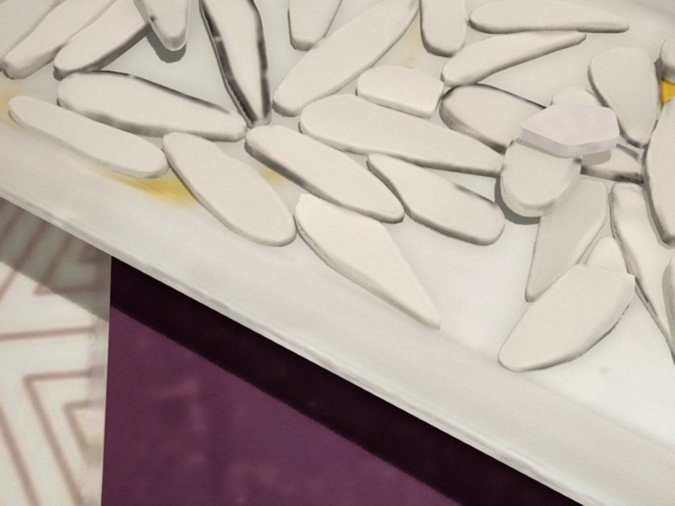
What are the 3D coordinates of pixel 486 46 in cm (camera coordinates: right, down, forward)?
(3.6, -5.0, 29.7)

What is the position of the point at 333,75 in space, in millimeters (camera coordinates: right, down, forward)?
(-1, -43, 295)

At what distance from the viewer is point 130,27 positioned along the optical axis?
0.310 meters

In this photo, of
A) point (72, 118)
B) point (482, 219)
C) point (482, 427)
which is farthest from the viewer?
point (72, 118)

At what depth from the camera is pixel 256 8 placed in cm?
31.1

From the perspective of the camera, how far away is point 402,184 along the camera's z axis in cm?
27.4

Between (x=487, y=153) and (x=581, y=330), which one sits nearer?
(x=581, y=330)

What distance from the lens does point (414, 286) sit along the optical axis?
25.8cm

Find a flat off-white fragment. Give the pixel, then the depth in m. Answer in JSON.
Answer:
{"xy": [589, 216], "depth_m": 0.265}

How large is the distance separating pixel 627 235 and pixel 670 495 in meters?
0.067

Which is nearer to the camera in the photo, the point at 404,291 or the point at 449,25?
the point at 404,291

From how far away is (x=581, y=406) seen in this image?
0.240 meters

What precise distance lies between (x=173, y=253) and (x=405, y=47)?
8.8 centimetres

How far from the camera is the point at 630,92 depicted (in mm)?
285

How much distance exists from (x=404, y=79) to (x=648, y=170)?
0.063m

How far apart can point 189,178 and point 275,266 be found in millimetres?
35

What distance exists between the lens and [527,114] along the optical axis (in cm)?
28.3

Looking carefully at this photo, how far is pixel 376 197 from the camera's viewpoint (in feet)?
0.895
